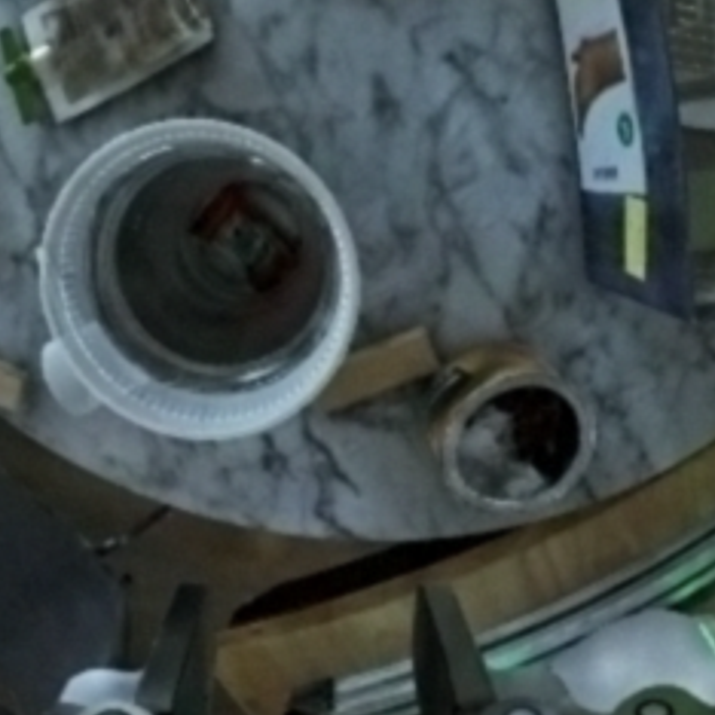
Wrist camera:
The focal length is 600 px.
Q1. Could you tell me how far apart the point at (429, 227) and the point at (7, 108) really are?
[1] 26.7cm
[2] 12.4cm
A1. [1] 26.7cm

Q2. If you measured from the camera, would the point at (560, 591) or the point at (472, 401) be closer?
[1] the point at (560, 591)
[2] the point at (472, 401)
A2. [2] the point at (472, 401)

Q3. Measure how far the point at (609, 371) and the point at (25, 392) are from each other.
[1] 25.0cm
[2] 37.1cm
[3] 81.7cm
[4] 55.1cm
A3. [2] 37.1cm

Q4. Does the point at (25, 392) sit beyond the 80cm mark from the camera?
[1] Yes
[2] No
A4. [2] No

